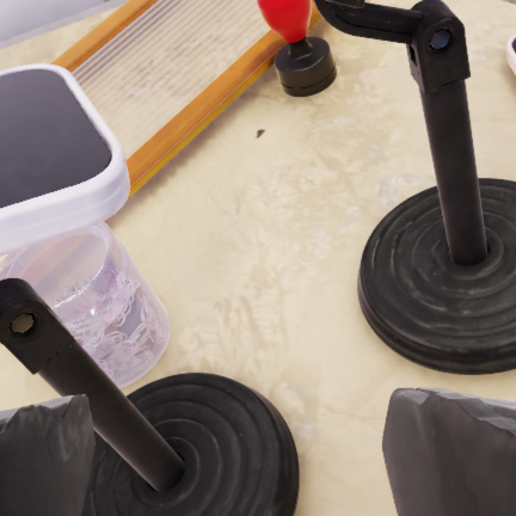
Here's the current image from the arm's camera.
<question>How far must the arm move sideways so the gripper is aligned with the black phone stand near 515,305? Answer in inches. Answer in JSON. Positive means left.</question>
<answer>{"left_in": -5}</answer>
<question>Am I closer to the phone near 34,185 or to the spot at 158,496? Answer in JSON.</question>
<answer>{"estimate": "phone near 34,185"}</answer>
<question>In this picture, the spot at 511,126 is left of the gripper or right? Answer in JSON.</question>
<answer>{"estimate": "right"}</answer>
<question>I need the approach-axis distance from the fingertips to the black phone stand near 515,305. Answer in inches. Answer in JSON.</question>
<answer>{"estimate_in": 7}</answer>
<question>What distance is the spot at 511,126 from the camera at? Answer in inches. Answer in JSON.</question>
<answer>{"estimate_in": 17}</answer>
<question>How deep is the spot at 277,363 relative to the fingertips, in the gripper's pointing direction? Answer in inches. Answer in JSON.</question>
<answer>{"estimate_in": 7}</answer>
